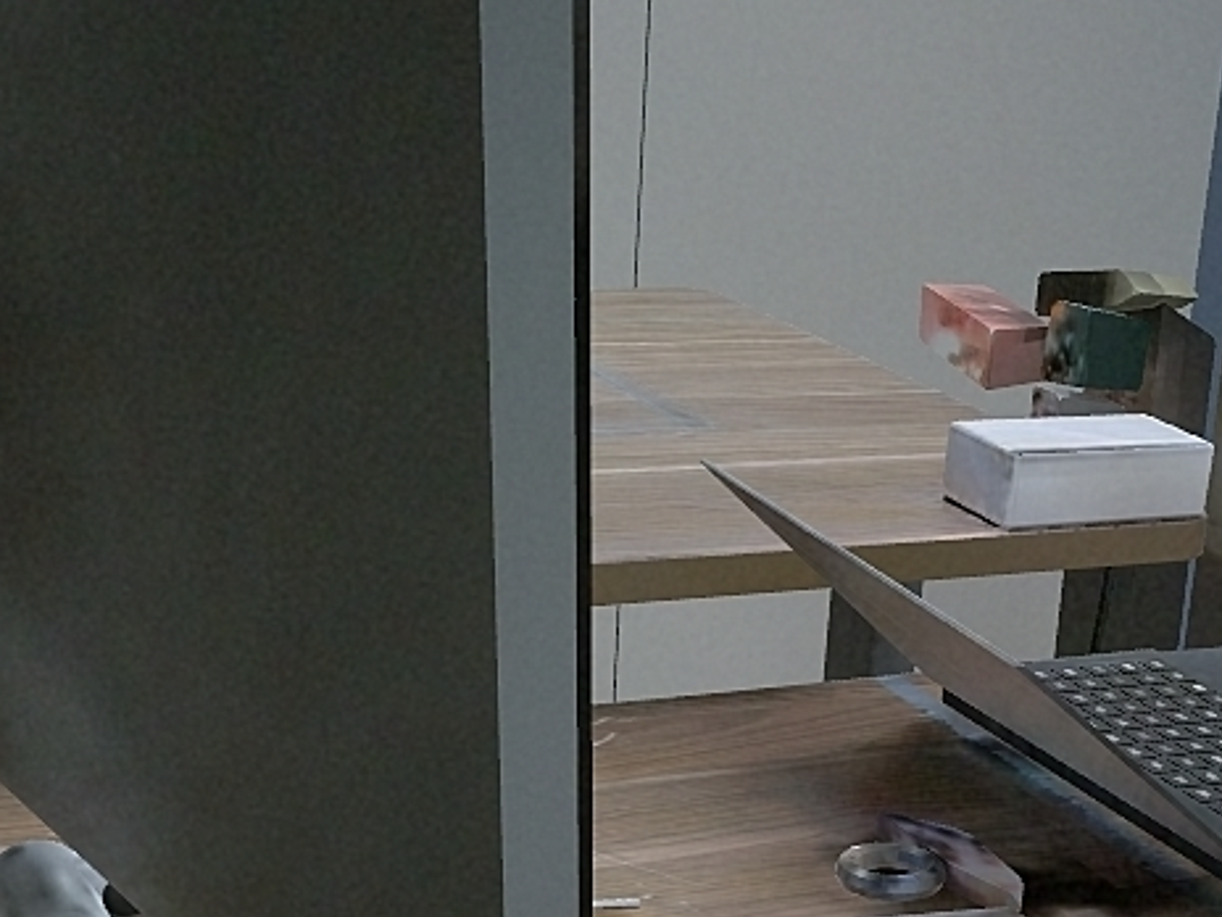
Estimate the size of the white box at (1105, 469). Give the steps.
True size: about 15.6 cm
Endpoints: (943, 476), (1210, 465)
Apparent size = sqrt((1210 - 943)^2 + (476 - 465)^2) = 267 px
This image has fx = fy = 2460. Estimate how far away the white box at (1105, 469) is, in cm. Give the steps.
Depth = focal length * true size / apparent size = 2460 * 15.6 / 267 = 143.7 cm
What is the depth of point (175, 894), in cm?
68.4
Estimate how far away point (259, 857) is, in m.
0.615
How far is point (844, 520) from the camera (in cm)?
138.0
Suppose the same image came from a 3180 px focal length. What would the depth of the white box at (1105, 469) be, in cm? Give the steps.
Depth = focal length * true size / apparent size = 3180 * 15.6 / 267 = 185.8 cm
